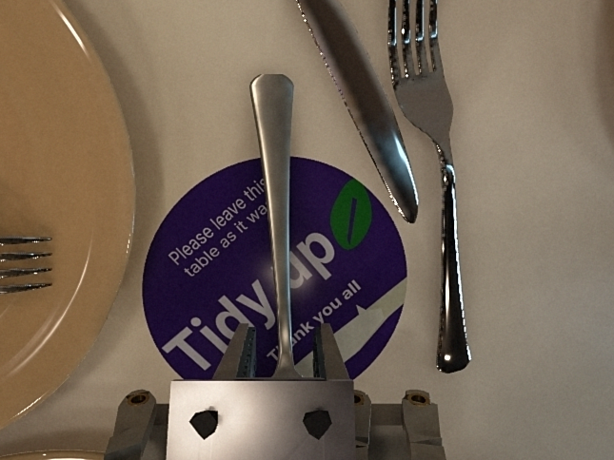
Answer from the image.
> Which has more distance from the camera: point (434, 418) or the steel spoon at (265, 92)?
My answer is the steel spoon at (265, 92).
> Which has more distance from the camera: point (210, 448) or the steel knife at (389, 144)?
My answer is the steel knife at (389, 144).
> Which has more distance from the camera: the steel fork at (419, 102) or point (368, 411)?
My answer is the steel fork at (419, 102).
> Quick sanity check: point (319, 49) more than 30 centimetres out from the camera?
No.
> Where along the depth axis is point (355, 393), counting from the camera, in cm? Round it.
About 13 centimetres from the camera.
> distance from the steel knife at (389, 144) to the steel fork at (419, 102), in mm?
Around 22 millimetres, point to point.
